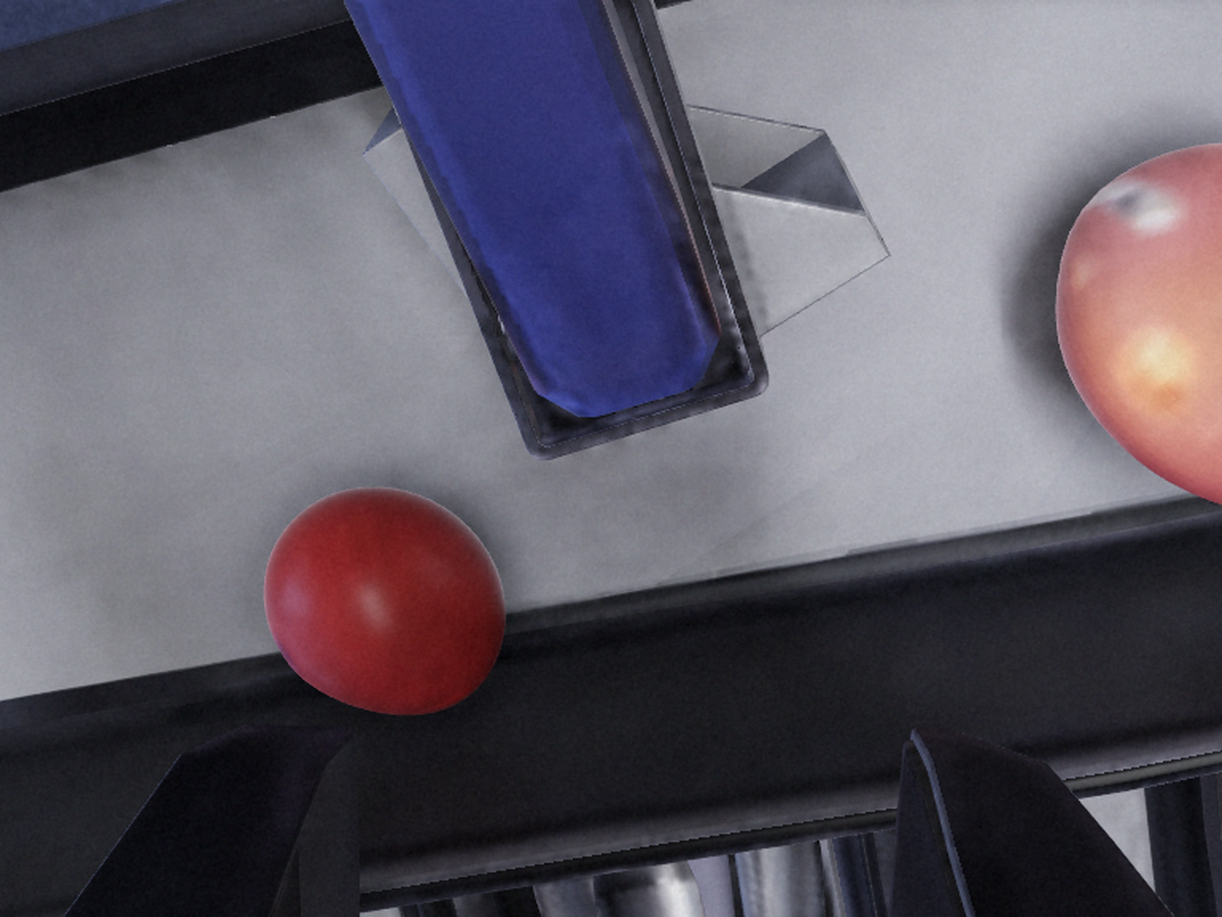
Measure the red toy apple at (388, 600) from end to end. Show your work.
True span ≈ 3.1 cm
Endpoints: (264, 600), (503, 600)
Span in the image = 503 - 264 = 239 px
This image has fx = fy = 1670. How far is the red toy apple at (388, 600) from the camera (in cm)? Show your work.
Depth = focal length · true span / span in the image = 1670 · 3.1 / 239 = 21.7 cm
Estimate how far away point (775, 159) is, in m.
0.213
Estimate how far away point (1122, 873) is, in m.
0.129
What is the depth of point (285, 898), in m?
0.130
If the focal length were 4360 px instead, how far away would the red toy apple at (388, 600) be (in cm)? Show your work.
Depth = focal length · true span / span in the image = 4360 · 3.1 / 239 = 56.6 cm
